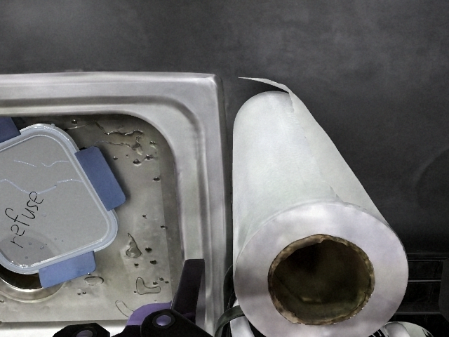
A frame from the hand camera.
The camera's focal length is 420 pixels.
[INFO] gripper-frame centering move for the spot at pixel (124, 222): left: 16.5 cm, down: 10.6 cm
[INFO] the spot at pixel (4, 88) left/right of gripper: left
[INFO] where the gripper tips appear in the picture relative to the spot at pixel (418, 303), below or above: above
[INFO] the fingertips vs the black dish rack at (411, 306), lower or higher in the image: higher
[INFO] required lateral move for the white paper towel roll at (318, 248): right
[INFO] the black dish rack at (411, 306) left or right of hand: right
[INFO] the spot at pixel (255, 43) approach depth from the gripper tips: 18.3 cm
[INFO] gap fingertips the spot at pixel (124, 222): 39.9 cm
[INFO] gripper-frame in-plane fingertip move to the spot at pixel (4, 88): left: 21.2 cm, up: 6.4 cm
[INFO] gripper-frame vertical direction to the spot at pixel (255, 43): up
